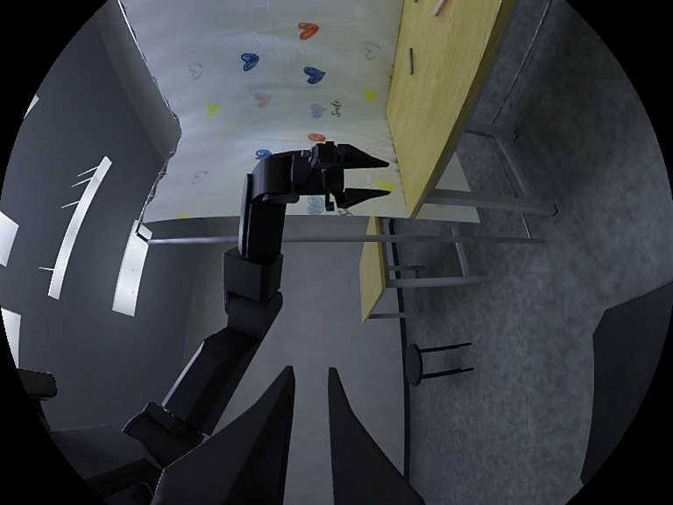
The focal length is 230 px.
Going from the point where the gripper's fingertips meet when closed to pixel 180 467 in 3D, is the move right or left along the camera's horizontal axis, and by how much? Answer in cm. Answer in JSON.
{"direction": "left", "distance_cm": 2.6}

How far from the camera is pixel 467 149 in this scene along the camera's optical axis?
1.44 metres

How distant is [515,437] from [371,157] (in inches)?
60.63

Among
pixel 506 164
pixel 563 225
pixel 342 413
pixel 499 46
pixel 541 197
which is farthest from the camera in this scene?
pixel 506 164

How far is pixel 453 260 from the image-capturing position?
1791 mm

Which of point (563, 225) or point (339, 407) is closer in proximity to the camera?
point (339, 407)

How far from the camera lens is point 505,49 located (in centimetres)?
73.2

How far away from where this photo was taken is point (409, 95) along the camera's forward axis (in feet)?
2.06

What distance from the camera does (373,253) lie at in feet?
4.87

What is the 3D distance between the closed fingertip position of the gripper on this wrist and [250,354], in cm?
35.6

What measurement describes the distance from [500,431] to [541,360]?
1.866 feet

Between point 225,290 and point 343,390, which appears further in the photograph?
point 225,290

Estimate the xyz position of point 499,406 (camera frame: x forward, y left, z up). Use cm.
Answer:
(95.4, -98.5, -92.7)

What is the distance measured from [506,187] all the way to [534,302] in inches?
25.77

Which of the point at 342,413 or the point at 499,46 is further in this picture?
the point at 499,46

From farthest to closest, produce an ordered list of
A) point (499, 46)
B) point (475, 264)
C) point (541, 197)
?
point (475, 264) > point (541, 197) > point (499, 46)

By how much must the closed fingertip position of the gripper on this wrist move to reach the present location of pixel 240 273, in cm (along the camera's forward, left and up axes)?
(31.6, 17.0, 1.8)

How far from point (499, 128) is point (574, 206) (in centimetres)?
55.8

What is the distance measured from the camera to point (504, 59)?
776 millimetres

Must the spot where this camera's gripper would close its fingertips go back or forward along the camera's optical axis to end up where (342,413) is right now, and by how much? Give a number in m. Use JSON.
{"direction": "back", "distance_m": 0.038}

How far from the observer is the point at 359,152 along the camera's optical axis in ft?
1.08

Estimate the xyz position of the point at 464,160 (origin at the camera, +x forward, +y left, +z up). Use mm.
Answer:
(1517, -975, 700)

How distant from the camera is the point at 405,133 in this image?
2.382ft

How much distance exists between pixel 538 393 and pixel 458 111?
126.1 centimetres

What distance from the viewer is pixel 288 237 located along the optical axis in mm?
788

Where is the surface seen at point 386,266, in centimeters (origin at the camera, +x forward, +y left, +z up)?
(133.6, -28.7, -7.9)

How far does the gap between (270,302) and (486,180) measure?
1488 millimetres
